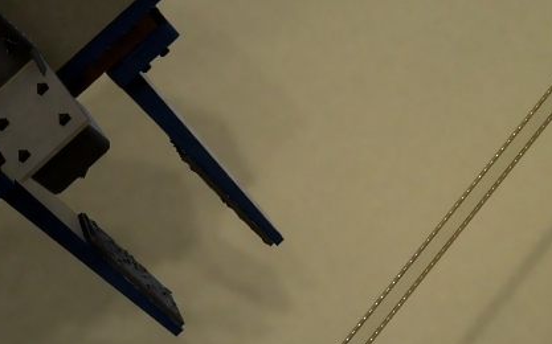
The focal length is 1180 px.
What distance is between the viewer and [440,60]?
52.8 centimetres

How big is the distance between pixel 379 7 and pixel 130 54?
19.7 cm

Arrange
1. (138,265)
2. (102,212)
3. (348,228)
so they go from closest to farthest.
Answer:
(138,265), (348,228), (102,212)

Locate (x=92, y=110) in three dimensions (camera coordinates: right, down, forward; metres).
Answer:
(-0.088, -0.029, 0.567)

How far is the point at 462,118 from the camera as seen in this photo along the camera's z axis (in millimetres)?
511

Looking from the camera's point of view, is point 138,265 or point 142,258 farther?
point 142,258

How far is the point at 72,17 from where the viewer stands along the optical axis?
0.368m

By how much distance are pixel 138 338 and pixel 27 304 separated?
0.058 metres

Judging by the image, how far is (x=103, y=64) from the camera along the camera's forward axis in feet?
1.250

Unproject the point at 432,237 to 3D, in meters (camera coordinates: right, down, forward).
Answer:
(0.045, 0.019, 0.335)

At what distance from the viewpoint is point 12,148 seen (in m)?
0.354

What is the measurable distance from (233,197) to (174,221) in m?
0.114

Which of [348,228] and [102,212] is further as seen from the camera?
[102,212]

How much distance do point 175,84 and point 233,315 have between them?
0.124m

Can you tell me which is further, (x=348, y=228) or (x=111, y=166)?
(x=111, y=166)

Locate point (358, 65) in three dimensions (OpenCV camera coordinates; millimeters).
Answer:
(38, -49, 538)

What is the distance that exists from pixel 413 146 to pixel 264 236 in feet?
0.363

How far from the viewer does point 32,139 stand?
352mm

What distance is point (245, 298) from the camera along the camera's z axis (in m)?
0.500

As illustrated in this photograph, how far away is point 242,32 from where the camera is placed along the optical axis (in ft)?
1.852

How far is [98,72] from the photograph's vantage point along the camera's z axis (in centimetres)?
38.1

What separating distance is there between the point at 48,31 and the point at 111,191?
0.603 ft

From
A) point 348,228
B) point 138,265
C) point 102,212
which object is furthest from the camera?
point 102,212
